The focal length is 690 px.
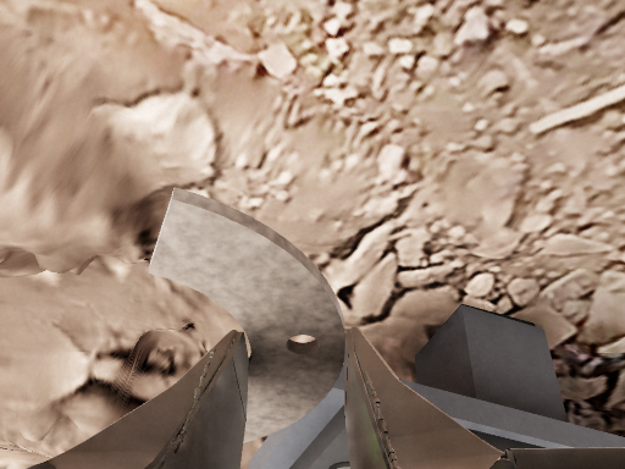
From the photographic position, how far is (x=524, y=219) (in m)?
0.327

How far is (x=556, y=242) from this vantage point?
0.342m

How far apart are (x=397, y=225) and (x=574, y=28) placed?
11.7cm

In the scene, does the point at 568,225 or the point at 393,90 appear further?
the point at 568,225

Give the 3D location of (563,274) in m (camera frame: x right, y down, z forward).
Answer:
(0.134, 0.021, 0.368)

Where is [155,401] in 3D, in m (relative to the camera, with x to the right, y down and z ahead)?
(-0.023, 0.024, 0.101)

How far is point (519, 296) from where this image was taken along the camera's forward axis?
0.373 m

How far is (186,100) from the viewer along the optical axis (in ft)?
0.953

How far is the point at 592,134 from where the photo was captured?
299 mm

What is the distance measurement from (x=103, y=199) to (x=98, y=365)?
0.122m

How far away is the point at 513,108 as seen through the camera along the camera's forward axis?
290 mm

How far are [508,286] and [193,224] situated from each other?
0.931ft

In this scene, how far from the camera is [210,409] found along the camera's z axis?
0.350ft

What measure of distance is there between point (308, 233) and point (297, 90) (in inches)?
2.53

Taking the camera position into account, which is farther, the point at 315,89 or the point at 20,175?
the point at 315,89

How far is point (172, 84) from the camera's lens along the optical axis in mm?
291

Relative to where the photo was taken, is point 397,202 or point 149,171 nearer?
point 149,171

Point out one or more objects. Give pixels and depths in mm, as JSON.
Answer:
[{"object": "curved grey metal plate", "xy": [269, 297], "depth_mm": 132}]
